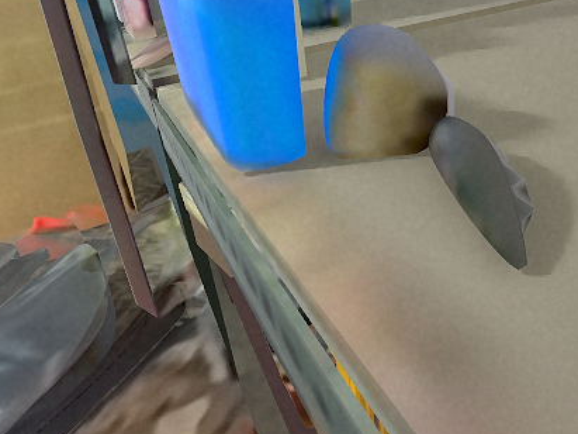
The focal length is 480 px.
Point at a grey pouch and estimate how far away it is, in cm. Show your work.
Position in the image: (494, 176)
Edge pixels: (462, 208), (512, 169)
Apparent span = sqrt((512 - 462)^2 + (208 - 169)^2) = 63 px
Actual span ≈ 1.7 cm
Depth = focal length * actual span / apparent span = 480 * 1.7 / 63 = 13.0 cm
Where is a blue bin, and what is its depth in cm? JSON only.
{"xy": [243, 95], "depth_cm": 16.7}
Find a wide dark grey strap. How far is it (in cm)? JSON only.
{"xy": [148, 337], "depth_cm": 50.0}
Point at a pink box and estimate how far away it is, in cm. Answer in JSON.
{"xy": [134, 26], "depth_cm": 55.1}
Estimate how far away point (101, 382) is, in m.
0.45
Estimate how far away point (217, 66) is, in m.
0.16
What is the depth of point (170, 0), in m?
0.20
